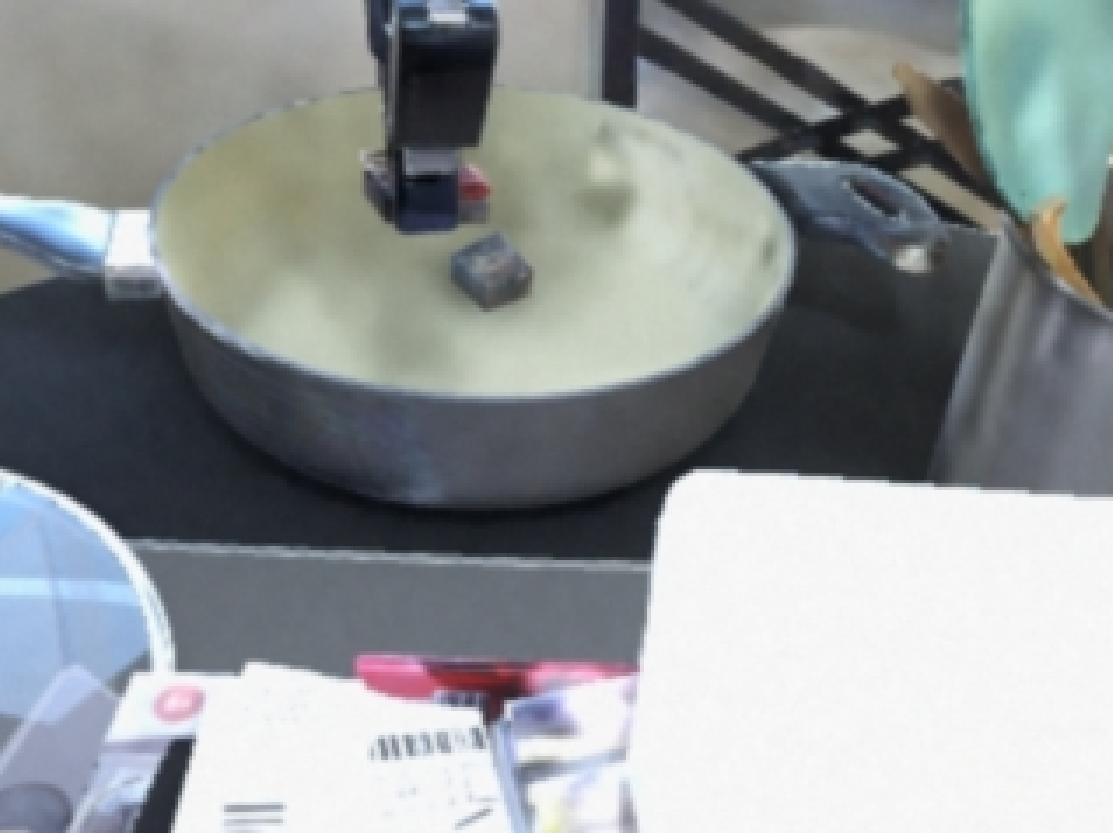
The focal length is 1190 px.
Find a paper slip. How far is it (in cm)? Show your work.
Pixel: (442, 806)
Endpoints: (378, 821), (499, 788)
Span in pixels = √((499 − 378)² + (821 − 788)²) = 125 px
True span ≈ 2.1 cm
Depth = focal length × true span / span in pixels = 1190 × 2.1 / 125 = 20.0 cm
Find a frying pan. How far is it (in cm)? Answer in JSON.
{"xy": [673, 341], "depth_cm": 57.1}
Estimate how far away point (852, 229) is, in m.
0.552
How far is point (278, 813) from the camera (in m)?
0.203
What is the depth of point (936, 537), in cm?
23.5
